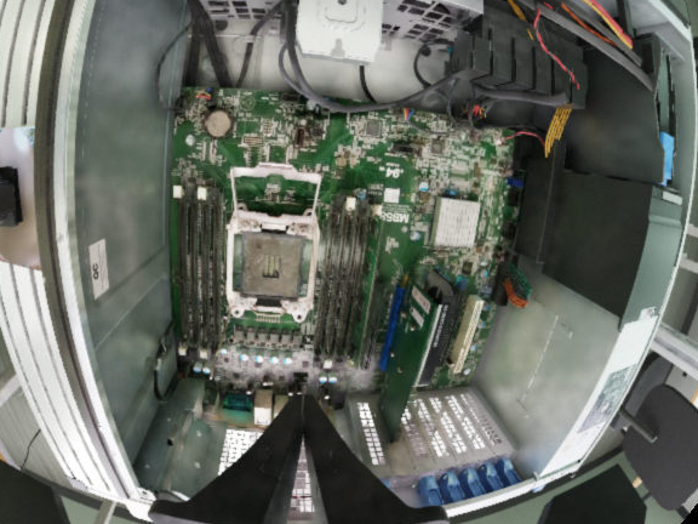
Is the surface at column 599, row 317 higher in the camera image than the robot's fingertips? yes
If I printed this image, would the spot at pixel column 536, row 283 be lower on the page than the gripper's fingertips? no
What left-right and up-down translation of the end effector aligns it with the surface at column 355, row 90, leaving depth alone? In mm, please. right by 40 millimeters, then up by 134 millimeters
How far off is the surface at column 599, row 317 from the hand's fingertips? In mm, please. 225 millimeters
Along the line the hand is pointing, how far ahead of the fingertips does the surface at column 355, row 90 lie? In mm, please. 188 millimeters
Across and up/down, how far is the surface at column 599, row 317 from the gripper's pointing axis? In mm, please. right by 219 millimeters, then down by 15 millimeters
